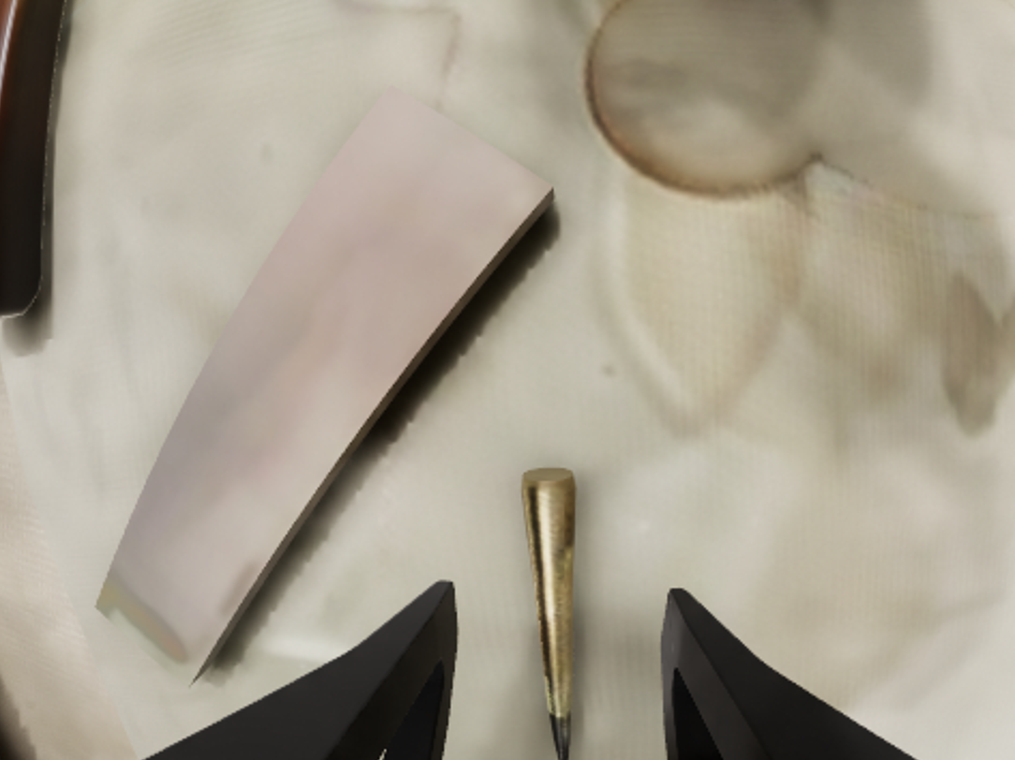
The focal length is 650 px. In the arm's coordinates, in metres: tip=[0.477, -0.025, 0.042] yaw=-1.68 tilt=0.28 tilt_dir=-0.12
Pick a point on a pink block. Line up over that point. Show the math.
Pink block: pixel (234, 454)
Where the gripper would land: (564, 494)
Gap right in the picture ≈ -0.109 m
Gap up in the picture ≈ 0.008 m
Picture right, in the arm's axes = (cos(yaw), sin(yaw)) = (cos(-1.68), sin(-1.68)) = (-0.109, -0.994)
Picture up, in the arm's axes = (-sin(yaw), cos(yaw)) = (0.994, -0.109)
Move = gap right * picture right + gap up * picture up = -0.109 * (-0.109, -0.994) + 0.008 * (0.994, -0.109) = (0.020, 0.107) m
Goal = tip + move = (0.477, -0.025) + (0.020, 0.107) = (0.497, 0.082) m
Distance to move = sqrt(0.020^2 + 0.107^2) = 0.109 m
Lined up to begin with (within 0.02 m)? 0.109 >= 0.02, so no
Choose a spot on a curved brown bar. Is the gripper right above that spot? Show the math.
Curved brown bar: pixel (5, 282)
Where the gripper would land: (564, 494)
Gap right in the picture ≈ -0.213 m
Gap up in the picture ≈ 0.071 m
Picture right, in the arm's axes = (cos(yaw), sin(yaw)) = (cos(-1.68), sin(-1.68)) = (-0.109, -0.994)
Picture up, in the arm's axes = (-sin(yaw), cos(yaw)) = (0.994, -0.109)
Move = gap right * picture right + gap up * picture up = -0.213 * (-0.109, -0.994) + 0.071 * (0.994, -0.109) = (0.094, 0.204) m
Goal = tip + move = (0.477, -0.025) + (0.094, 0.204) = (0.571, 0.179) m
Distance to move = sqrt(0.094^2 + 0.204^2) = 0.225 m
Lined up (within 0.02 m)? 0.225 >= 0.02, so no
